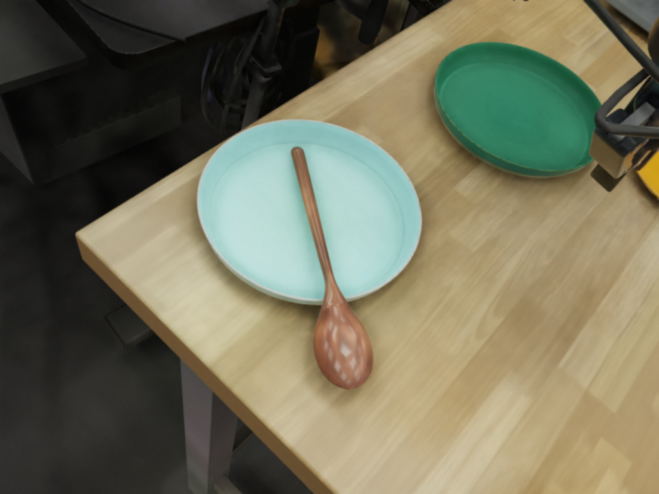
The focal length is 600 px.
the depth at the brown spoon at 343,359? Tell me briefly. -> 406 mm, roughly.
the depth at point 157,206? Tell me briefly. -> 488 mm, roughly.
the depth at the green plate at 493,85? Tell me briefly. -> 649 mm, roughly.
the depth at point 588,91? Tell me briefly. -> 644 mm, roughly.
the depth at point 49,271? Tell me briefly. -> 1220 mm, roughly.
the depth at point 554,451? Tell me briefly. -> 433 mm, roughly.
Find the real distance, not the image one, between the green plate at 493,85 and the brown spoon at 343,359. Answer in a sentence. -> I'd say 387 mm.
